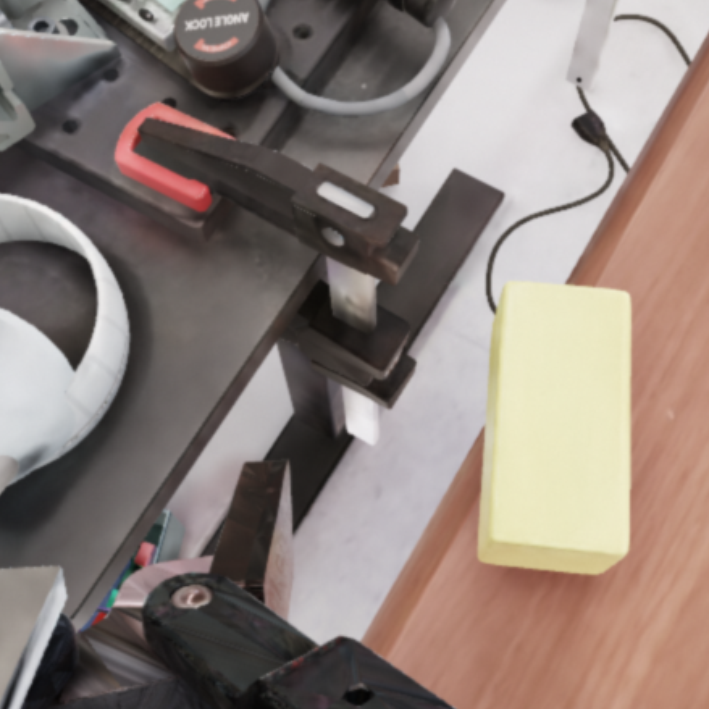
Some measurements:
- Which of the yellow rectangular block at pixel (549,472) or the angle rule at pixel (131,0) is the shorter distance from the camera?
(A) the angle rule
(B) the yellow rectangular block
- (B)
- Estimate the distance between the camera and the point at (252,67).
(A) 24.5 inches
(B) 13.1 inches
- (B)
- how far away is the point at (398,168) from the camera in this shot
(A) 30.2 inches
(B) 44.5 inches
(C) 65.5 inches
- (B)
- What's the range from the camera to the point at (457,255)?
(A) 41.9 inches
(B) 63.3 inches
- (A)
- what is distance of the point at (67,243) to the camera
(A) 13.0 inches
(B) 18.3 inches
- (A)
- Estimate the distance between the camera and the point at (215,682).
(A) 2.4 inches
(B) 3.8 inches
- (B)
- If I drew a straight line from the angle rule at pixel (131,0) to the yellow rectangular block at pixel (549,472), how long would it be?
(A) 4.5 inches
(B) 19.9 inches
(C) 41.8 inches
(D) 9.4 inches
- (D)
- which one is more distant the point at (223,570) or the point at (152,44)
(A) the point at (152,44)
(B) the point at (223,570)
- (A)
